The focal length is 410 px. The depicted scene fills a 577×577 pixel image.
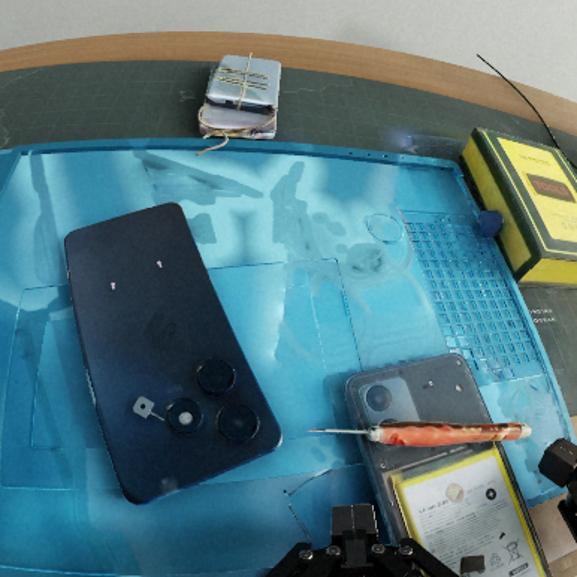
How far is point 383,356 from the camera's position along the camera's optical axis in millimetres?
222

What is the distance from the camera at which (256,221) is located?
263 mm

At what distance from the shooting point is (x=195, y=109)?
0.330 m

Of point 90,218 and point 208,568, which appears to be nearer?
point 208,568

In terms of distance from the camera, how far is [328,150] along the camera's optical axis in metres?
0.310

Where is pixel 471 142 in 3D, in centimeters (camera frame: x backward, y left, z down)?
(-32.7, -15.9, -13.2)

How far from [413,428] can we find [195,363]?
10.9cm

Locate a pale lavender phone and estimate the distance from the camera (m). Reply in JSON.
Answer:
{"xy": [223, 120], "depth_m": 0.309}

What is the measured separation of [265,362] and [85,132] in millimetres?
244

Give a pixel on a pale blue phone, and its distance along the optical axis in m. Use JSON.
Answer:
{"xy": [227, 87], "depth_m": 0.322}

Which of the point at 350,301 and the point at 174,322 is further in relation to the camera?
the point at 350,301

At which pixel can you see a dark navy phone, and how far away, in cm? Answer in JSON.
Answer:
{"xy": [148, 320], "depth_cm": 20.8}

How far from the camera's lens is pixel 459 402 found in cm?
20.1

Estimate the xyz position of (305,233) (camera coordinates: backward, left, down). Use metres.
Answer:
(-0.264, -0.011, -0.035)

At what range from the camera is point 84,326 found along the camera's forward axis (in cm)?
20.0

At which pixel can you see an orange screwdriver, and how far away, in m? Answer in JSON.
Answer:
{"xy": [500, 431], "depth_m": 0.182}

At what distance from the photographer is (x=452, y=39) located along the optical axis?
0.551 m

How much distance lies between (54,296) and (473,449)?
245mm

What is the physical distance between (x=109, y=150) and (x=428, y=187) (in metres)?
0.251

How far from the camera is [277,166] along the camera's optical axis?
0.297 m

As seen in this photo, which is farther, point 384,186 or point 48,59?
point 48,59
